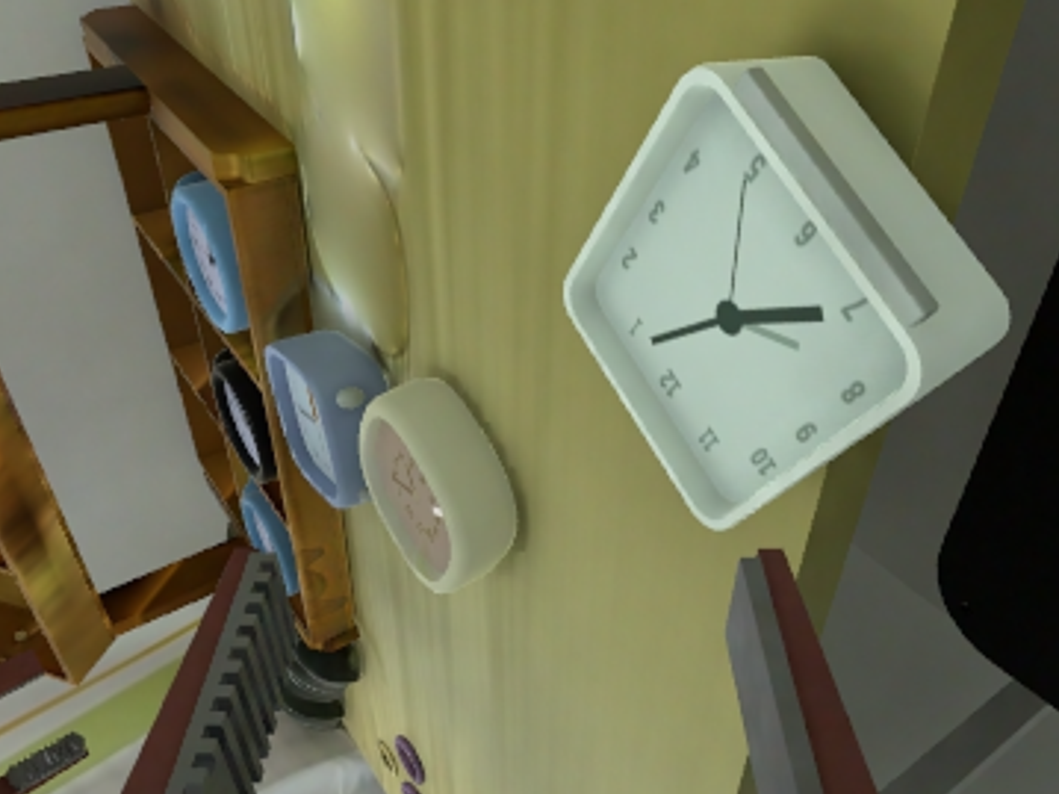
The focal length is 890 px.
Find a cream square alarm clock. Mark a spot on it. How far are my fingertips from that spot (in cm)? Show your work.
Where the fingertips would meet: at (510, 594), depth ≈ 14.1 cm
Cream square alarm clock: at (411, 470), depth ≈ 39.1 cm
Ahead = object depth - fingertip depth = 39.1 - 14.1 = 25.0 cm
Right of the fingertips ≈ -5.2 cm
Down from the fingertips ≈ -1.5 cm
Total distance = sqrt(ahead^2 + right^2 + down^2) = sqrt(25.0^2 + (-5.2)^2 + (-1.5)^2) = 25.6 cm
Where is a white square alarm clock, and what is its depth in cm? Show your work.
Position in the image: (756, 205)
Opposite edges: (652, 124), (868, 433)
Apparent size = sqrt((868 - 652)^2 + (433 - 124)^2) = 377 px
Real size ≈ 7.9 cm
Distance = focal length * real size / apparent size = 890 * 7.9 / 377 = 18.6 cm
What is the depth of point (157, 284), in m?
0.731
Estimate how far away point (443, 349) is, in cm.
40.2
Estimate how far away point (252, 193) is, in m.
0.463
